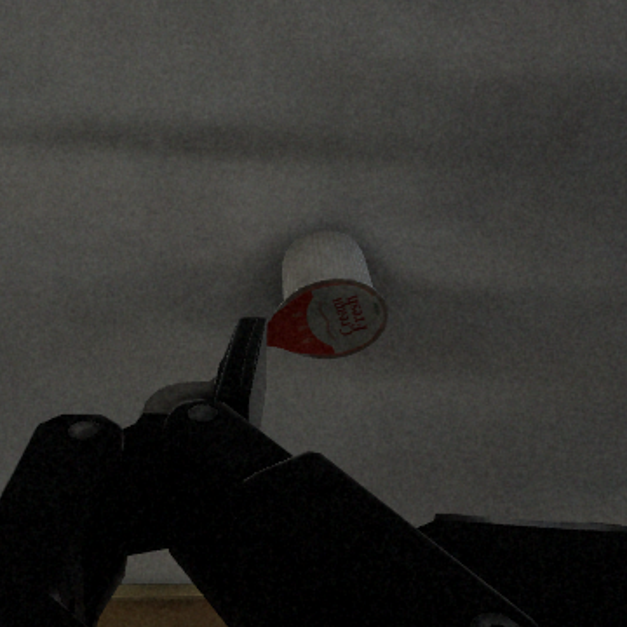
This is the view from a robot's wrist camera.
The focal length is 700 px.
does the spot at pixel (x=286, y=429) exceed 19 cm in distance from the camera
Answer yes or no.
yes
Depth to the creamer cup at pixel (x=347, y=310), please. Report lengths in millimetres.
approx. 214 mm
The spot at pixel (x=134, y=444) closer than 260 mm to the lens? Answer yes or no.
yes
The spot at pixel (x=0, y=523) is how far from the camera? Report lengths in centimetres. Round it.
approx. 9 cm
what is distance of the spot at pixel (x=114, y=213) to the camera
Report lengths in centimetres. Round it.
approx. 22 cm
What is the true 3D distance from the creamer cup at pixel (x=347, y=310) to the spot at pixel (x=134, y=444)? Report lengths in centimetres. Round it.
approx. 11 cm
